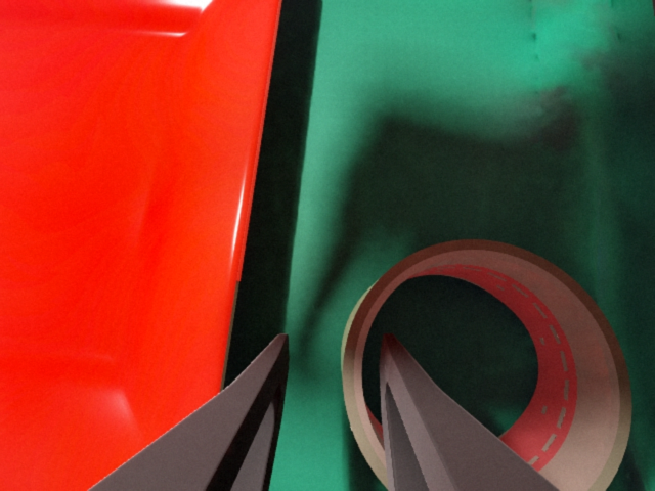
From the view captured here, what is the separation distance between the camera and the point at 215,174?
0.144 metres

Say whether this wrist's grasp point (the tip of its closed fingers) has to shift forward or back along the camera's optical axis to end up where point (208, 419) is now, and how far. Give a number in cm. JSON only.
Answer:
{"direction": "back", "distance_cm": 4.8}

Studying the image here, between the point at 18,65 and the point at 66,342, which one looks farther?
the point at 18,65

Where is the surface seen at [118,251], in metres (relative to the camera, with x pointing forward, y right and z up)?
(0.150, -0.093, -0.003)

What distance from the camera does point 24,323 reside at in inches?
5.70

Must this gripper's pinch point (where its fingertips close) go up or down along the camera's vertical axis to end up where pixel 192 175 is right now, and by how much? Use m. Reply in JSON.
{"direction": "up", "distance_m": 0.065}

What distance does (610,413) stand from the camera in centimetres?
10.2

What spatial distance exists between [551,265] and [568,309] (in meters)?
0.016

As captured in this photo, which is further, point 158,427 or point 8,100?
point 8,100

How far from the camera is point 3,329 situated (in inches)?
5.68

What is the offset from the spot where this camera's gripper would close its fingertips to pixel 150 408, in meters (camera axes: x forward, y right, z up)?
(0.015, -0.069, -0.027)

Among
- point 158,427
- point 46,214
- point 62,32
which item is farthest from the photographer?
point 62,32

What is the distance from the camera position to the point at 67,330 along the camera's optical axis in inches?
5.65

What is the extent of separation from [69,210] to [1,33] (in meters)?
0.111

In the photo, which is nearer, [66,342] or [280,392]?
[280,392]

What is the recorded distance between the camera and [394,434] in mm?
91

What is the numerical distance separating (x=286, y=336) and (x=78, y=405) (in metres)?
0.091

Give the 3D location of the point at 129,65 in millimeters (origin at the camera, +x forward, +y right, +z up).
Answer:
(171, -101, 91)

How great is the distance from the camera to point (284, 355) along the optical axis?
10.2 cm

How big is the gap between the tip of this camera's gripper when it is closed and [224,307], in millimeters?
46

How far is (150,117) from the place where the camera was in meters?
0.165

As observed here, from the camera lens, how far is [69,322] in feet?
0.473

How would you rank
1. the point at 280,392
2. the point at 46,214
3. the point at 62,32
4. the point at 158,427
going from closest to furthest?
the point at 280,392
the point at 158,427
the point at 46,214
the point at 62,32

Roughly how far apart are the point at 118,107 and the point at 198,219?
3.12 inches

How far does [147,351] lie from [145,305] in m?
0.019

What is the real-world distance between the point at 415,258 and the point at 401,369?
0.042 meters

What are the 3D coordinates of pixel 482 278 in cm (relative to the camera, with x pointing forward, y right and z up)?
(14.2, 6.5, -1.4)
